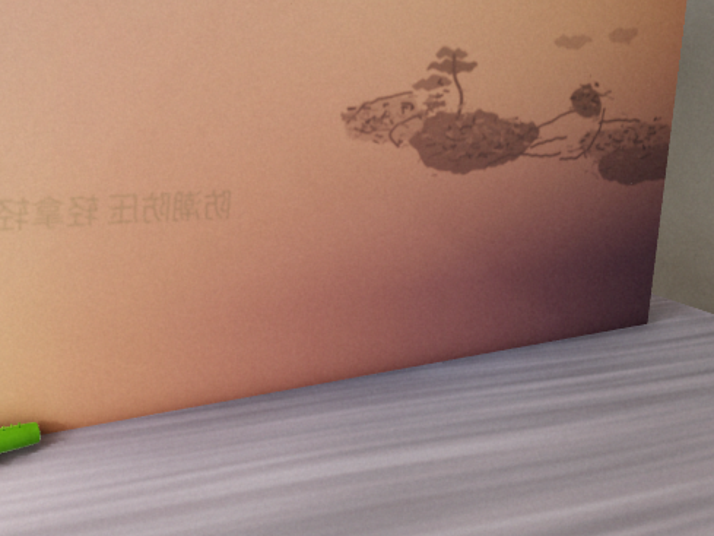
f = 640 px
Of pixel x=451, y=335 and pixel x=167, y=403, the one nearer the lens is pixel x=167, y=403.
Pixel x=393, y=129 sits 56 centimeters from the camera.
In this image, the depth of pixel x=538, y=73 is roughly 61 centimeters.
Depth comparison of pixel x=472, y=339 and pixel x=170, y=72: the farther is pixel x=472, y=339.
